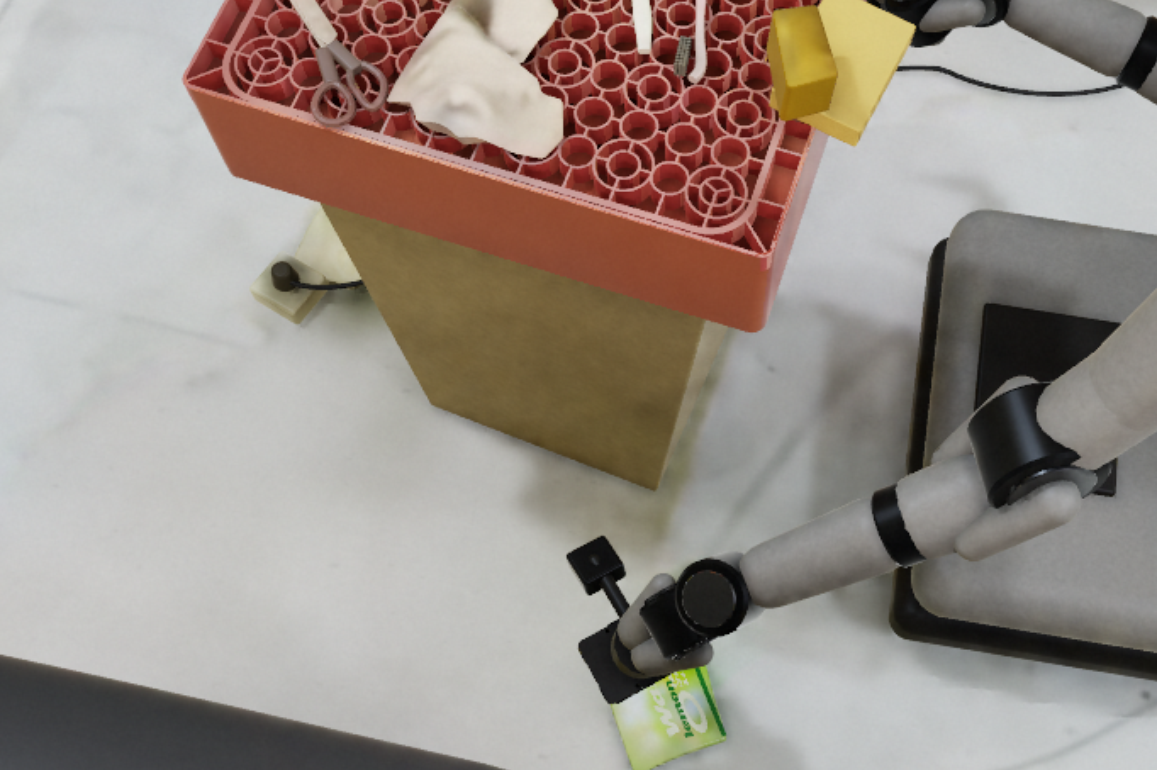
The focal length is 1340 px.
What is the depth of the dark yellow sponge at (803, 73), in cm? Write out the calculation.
Physical size ≈ 7.5 cm
Opposite edges: (791, 8), (812, 114)
Size in pixels = √((812 - 791)² + (114 - 8)²) = 108 px
Depth = focal length · physical size / size in pixels = 1340 · 7.5 / 108 = 93.1 cm
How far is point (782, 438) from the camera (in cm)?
159.9
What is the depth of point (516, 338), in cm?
132.4
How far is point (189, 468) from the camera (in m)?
1.569
